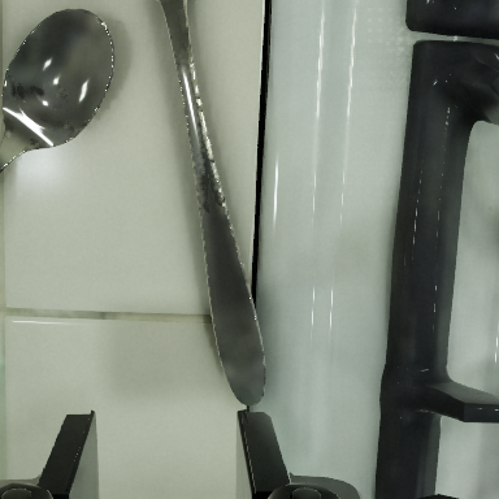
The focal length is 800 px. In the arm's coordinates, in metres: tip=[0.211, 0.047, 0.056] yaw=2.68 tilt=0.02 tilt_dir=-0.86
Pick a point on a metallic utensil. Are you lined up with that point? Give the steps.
Metallic utensil: pixel (250, 387)
Spot straight below the gripper: (178, 344)
Offset right in the image ≈ 0.023 m
Offset up in the image ≈ -0.013 m
Image right, in the arm's axes = (cos(yaw), sin(yaw)) = (cos(2.68), sin(2.68)) = (-0.895, 0.445)
Image up, in the arm's axes = (-sin(yaw), cos(yaw)) = (-0.445, -0.895)
Move = offset right × image right + offset up × image up = 0.023 × (-0.895, 0.445) + (-0.013) × (-0.445, -0.895) = (-0.015, 0.022) m
Goal = tip + move = (0.211, 0.047) + (-0.015, 0.022) = (0.196, 0.069) m
Distance to move = √((-0.015)² + 0.022²) = 0.027 m
Lined up (within 0.02 m)? 0.027 ≥ 0.02, so no
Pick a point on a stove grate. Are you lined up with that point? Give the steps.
Stove grate: pixel (428, 244)
Spot straight below the gripper: (178, 344)
Offset right in the image ≈ 0.079 m
Offset up in the image ≈ 0.032 m
Image right, in the arm's axes = (cos(yaw), sin(yaw)) = (cos(2.68), sin(2.68)) = (-0.895, 0.445)
Image up, in the arm's axes = (-sin(yaw), cos(yaw)) = (-0.445, -0.895)
Move = offset right × image right + offset up × image up = 0.079 × (-0.895, 0.445) + 0.032 × (-0.445, -0.895) = (-0.085, 0.007) m
Goal = tip + move = (0.211, 0.047) + (-0.085, 0.007) = (0.126, 0.054) m
Distance to move = √((-0.085)² + 0.007²) = 0.085 m
Lined up (within 0.02 m)? 0.085 ≥ 0.02, so no
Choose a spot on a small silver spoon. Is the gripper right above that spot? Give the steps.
Small silver spoon: pixel (70, 53)
Spot straight below the gripper: (178, 344)
Offset right in the image ≈ -0.032 m
Offset up in the image ≈ 0.090 m
Image right, in the arm's axes = (cos(yaw), sin(yaw)) = (cos(2.68), sin(2.68)) = (-0.895, 0.445)
Image up, in the arm's axes = (-sin(yaw), cos(yaw)) = (-0.445, -0.895)
Move = offset right × image right + offset up × image up = -0.032 × (-0.895, 0.445) + 0.090 × (-0.445, -0.895) = (-0.011, -0.095) m
Goal = tip + move = (0.211, 0.047) + (-0.011, -0.095) = (0.200, -0.048) m
Distance to move = √((-0.011)² + (-0.095)²) = 0.096 m
Lined up (within 0.02 m)? 0.096 ≥ 0.02, so no
